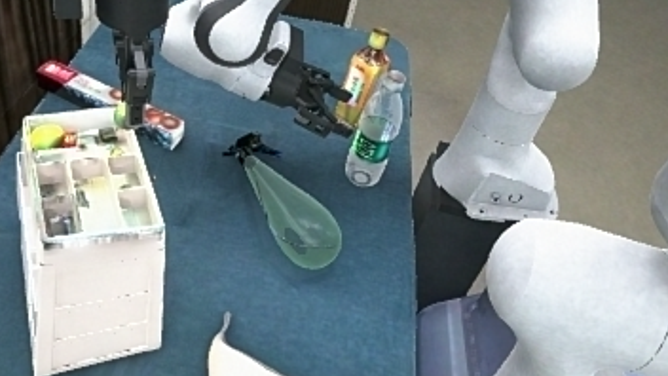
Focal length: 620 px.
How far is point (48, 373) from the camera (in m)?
0.77
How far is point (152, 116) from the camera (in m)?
1.11
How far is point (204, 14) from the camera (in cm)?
80.7
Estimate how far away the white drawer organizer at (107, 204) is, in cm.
79.0
